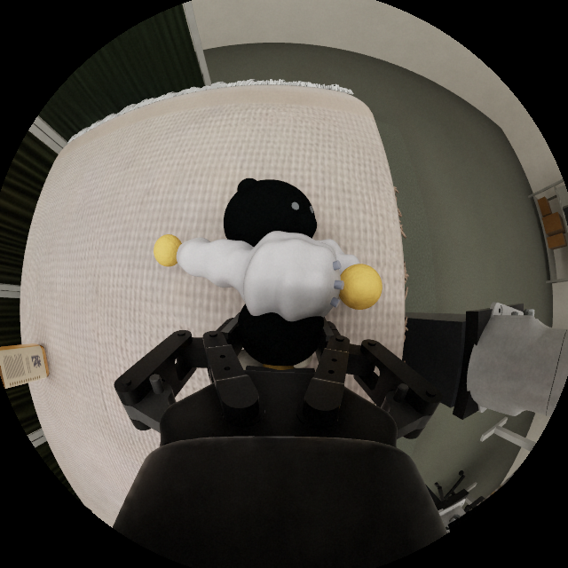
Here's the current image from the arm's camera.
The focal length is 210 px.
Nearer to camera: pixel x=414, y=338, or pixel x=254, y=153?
pixel x=254, y=153
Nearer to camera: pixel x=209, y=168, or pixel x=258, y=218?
pixel x=258, y=218
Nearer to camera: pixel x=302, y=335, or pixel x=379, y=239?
pixel x=302, y=335
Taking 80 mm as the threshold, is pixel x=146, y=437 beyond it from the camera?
yes
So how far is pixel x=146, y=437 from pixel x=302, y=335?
258 mm
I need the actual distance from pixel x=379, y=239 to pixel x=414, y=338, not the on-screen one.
259 mm
